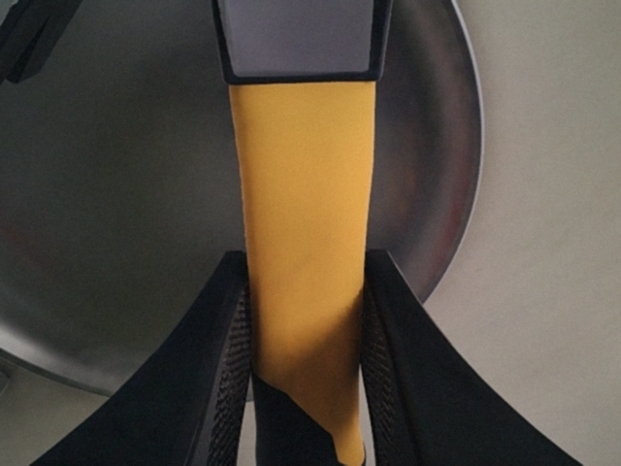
Measure pixel (447, 47) to pixel (506, 134), straight line. I need it in millimetres.

42 millimeters

Find the distance between pixel (62, 92) and the camera. I need it in millimetres.

150 millimeters

Depth reading at pixel (143, 395) in millimetres?

73 millimeters

